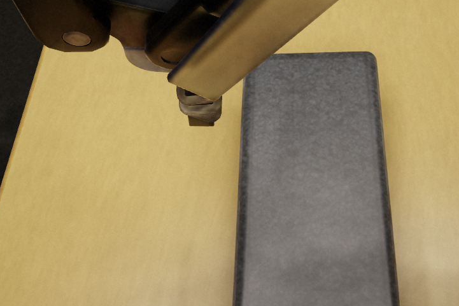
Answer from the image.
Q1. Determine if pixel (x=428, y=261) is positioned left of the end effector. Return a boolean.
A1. false

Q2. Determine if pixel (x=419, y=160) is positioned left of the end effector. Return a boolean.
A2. false

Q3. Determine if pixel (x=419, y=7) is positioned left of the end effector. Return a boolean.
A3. false

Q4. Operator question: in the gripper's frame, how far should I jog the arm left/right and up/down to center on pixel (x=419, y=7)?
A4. 5.5 centimetres right and 8.3 centimetres up

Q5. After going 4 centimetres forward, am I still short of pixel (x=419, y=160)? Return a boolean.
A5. true

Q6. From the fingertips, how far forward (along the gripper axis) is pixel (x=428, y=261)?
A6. around 5.7 centimetres

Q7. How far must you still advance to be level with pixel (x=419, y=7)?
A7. around 7.4 centimetres

